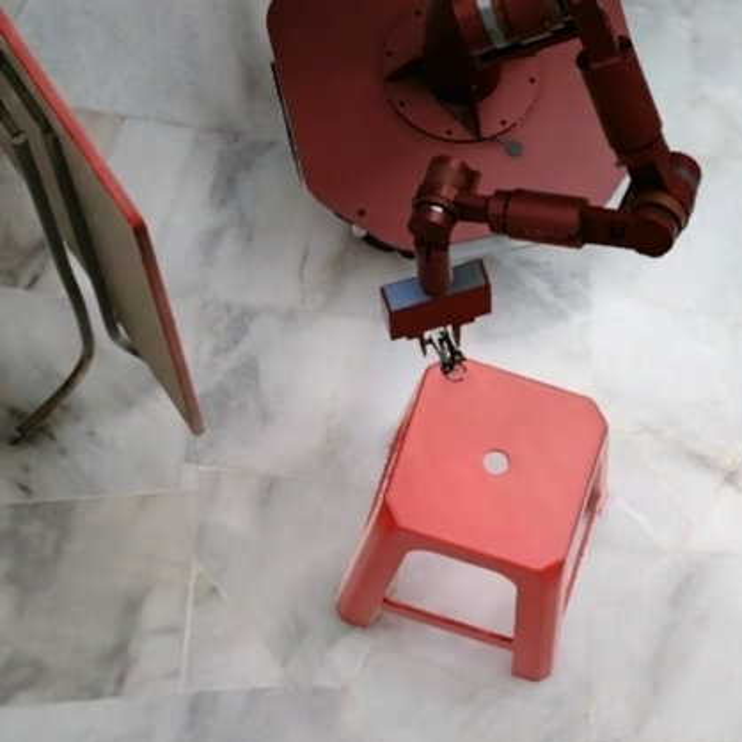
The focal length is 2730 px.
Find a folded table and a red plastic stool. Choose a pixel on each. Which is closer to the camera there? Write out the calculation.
Folded table: at (39, 119), depth ≈ 334.9 cm
Red plastic stool: at (442, 490), depth ≈ 388.5 cm
Depths: 334.9 < 388.5
Closer to the camera: folded table
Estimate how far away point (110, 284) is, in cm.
386.7
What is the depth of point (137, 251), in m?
3.313
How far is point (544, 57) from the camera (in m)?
4.318
